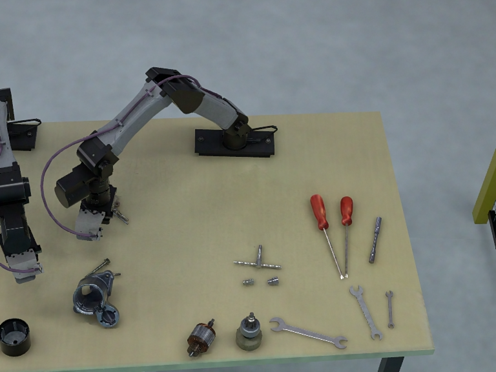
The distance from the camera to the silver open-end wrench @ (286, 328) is 8.6ft.
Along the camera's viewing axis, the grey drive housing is 8.4ft out.
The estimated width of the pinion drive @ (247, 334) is 0.2ft.
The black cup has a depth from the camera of 8.1ft.
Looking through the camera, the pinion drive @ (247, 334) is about 8.3ft away.
